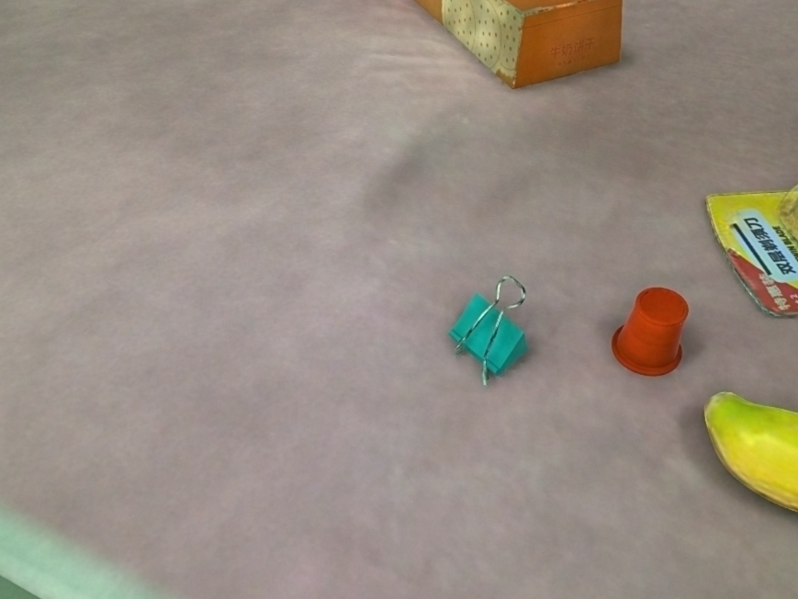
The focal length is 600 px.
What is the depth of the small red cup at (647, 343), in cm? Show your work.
Real span ≈ 3.8 cm
Endpoints: (643, 374), (655, 287)
Span in pixels = √((655 − 643)² + (374 − 287)²) = 88 px
Depth = focal length × real span / span in pixels = 600 × 3.8 / 88 = 25.9 cm
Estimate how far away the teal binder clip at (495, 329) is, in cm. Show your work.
Real span ≈ 3.3 cm
Endpoints: (470, 301), (519, 356)
Span in pixels = √((519 − 470)² + (356 − 301)²) = 74 px
Depth = focal length × real span / span in pixels = 600 × 3.3 / 74 = 26.8 cm
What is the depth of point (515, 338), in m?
0.258
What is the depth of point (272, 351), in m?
0.269
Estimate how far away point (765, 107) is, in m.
0.412
